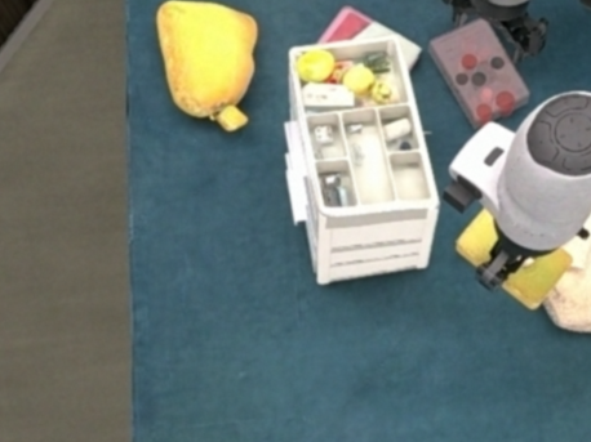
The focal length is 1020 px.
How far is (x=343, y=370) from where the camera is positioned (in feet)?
4.160

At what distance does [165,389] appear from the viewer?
4.178ft

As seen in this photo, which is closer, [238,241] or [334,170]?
[334,170]

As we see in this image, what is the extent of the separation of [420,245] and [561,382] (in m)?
0.250

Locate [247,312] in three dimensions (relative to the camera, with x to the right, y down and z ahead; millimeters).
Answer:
(-61, 115, 1297)

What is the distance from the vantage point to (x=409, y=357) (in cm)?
126.8

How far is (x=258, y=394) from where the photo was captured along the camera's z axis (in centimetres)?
126.5

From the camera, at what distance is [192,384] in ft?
4.178

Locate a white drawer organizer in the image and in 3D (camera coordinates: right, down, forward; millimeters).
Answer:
[405, 191], at (120, -32, 1110)

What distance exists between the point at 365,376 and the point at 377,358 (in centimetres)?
2.7

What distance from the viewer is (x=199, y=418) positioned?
1260 mm

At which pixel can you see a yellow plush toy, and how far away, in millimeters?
(195, 32), 1326 millimeters

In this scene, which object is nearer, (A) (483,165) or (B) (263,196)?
(A) (483,165)

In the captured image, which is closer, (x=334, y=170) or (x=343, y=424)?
(x=334, y=170)

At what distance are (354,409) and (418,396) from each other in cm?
8.0

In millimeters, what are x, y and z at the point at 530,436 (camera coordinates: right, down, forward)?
(284, 260, 1231)

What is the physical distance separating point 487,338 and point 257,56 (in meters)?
0.494

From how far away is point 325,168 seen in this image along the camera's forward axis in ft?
3.642

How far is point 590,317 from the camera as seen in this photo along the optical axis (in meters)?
1.234
